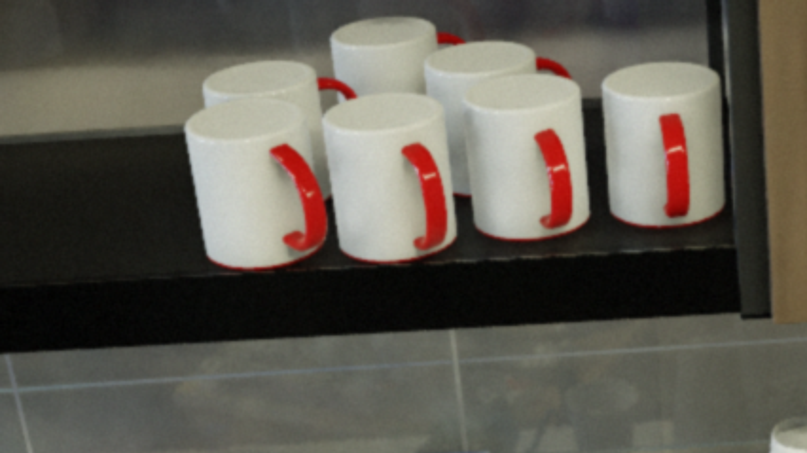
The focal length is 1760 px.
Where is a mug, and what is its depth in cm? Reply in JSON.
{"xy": [665, 144], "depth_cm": 116.9}
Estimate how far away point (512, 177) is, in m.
1.20
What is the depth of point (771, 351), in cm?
159.0
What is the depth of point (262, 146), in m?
1.17
